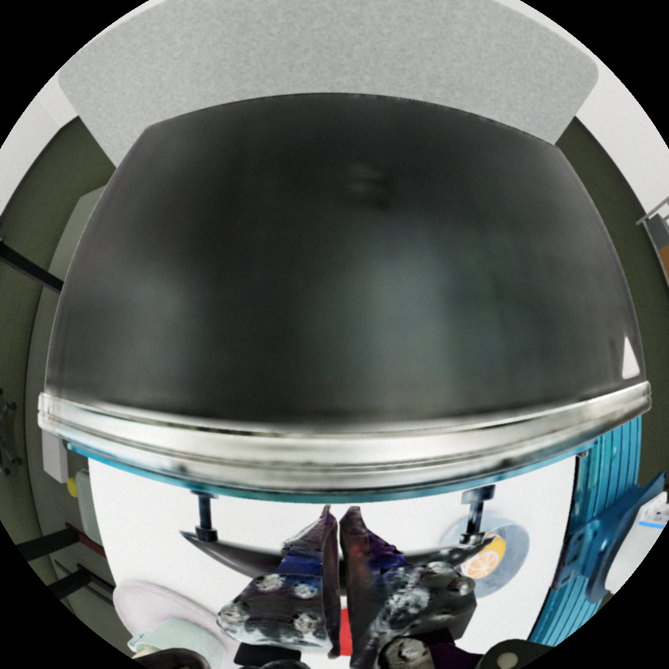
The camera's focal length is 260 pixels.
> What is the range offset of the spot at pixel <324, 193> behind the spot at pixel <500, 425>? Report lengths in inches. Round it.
1 inch
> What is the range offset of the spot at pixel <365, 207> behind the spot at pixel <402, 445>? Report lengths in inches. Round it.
1 inch
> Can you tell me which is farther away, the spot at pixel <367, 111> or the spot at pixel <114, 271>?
The spot at pixel <367, 111>
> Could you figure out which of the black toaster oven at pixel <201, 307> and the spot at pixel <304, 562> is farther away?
The black toaster oven at pixel <201, 307>
